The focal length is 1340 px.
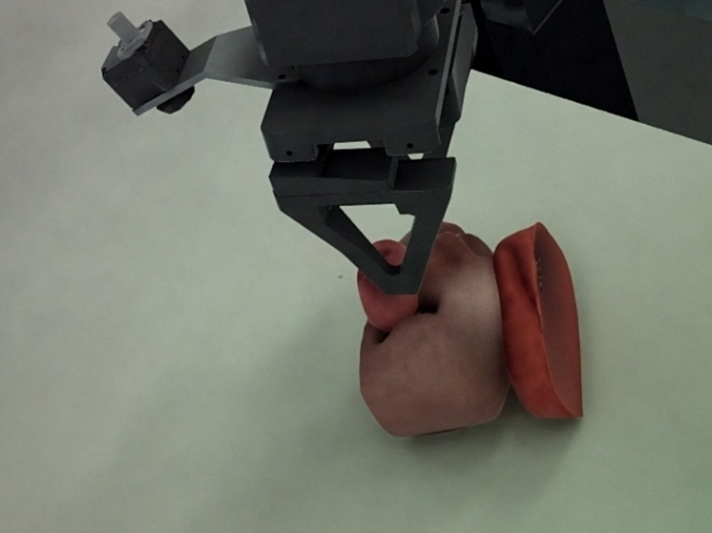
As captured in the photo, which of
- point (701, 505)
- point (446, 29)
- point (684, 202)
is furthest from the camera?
point (684, 202)

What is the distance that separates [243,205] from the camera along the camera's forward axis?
760 millimetres

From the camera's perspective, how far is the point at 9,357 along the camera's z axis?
0.754 meters

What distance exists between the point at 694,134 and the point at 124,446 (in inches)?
33.30

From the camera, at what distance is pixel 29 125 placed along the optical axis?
34.55 inches

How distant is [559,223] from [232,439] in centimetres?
19.5

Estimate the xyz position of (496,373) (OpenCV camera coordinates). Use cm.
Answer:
(6.0, 4.6, 57.5)

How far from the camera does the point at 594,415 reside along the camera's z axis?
0.601 metres

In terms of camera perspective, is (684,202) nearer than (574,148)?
Yes

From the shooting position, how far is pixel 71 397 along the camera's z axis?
719mm

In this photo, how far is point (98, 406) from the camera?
2.322ft

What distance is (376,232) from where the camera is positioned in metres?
0.712

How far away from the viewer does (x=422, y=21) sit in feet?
1.551

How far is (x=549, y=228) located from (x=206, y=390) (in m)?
0.193

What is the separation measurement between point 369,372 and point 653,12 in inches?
40.12

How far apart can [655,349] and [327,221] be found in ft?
0.599

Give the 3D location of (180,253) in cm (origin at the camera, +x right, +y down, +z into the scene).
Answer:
(-9.9, -0.8, 75.5)

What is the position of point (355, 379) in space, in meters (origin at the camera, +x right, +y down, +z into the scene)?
(0.000, 0.055, 0.659)

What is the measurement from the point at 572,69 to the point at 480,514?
1.833ft

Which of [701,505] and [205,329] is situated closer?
[701,505]

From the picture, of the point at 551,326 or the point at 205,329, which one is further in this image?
the point at 205,329

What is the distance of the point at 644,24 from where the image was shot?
4.840ft

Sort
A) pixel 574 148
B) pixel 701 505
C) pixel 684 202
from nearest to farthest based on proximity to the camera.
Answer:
1. pixel 701 505
2. pixel 684 202
3. pixel 574 148
